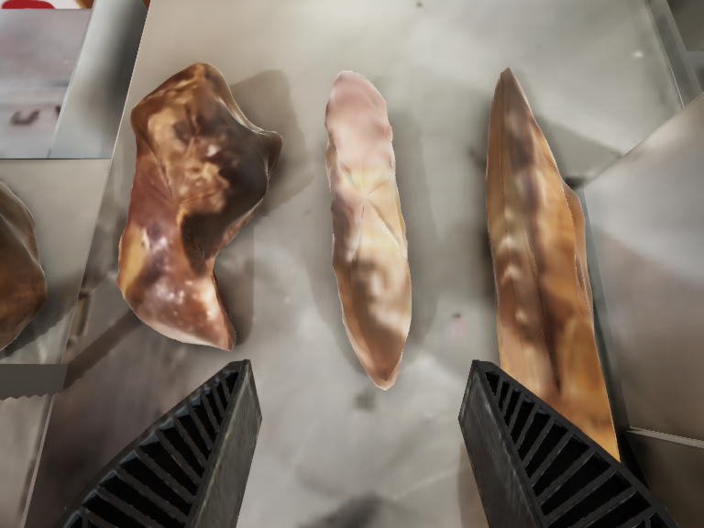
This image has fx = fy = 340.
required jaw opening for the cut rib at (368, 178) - 4.0 centimeters
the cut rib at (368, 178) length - 18.4 centimeters
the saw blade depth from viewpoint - 17.3 centimeters
